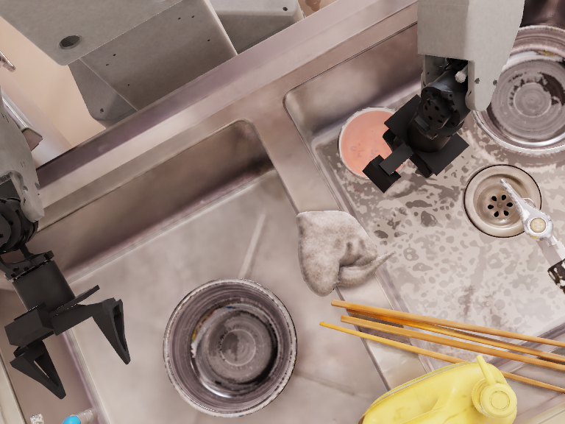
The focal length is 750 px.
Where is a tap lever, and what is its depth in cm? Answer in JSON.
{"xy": [541, 221], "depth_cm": 72.4}
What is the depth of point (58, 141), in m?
1.546
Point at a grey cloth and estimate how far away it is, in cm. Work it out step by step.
Location: (324, 246)
Edge pixels: (297, 215), (363, 281)
Apparent size = sqrt((363 - 297)^2 + (281 - 215)^2) = 93 px
Physical size ≈ 11.9 cm
Distance = focal length * physical size / apparent size = 750 * 11.9 / 93 = 96.0 cm
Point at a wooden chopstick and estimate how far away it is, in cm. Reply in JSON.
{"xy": [360, 322], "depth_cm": 92.6}
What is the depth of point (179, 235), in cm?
123.8
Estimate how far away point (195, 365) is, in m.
1.173
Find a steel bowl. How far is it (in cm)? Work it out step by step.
Location: (231, 361)
Edge pixels: (229, 277), (229, 417)
Apparent size = 417 - 277 = 140 px
Physical size ≈ 20.4 cm
Distance = focal length * physical size / apparent size = 750 * 20.4 / 140 = 109.3 cm
